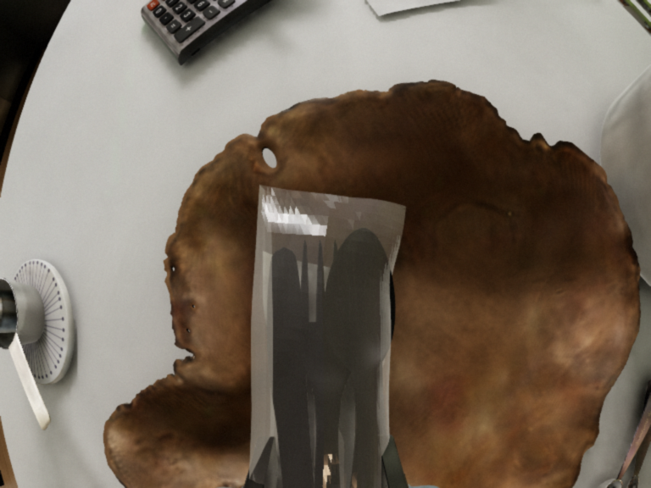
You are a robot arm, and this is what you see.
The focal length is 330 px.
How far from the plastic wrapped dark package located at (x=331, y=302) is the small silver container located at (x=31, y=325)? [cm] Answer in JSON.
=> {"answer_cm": 23.4}
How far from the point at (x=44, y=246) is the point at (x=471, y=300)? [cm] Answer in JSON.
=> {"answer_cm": 31.5}
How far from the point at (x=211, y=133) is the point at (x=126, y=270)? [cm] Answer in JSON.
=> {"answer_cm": 10.7}
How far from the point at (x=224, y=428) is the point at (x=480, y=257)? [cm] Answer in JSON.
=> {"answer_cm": 15.6}
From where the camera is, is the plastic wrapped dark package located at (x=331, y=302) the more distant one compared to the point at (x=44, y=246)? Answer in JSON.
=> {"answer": false}
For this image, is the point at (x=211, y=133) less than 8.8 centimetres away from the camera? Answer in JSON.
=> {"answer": false}
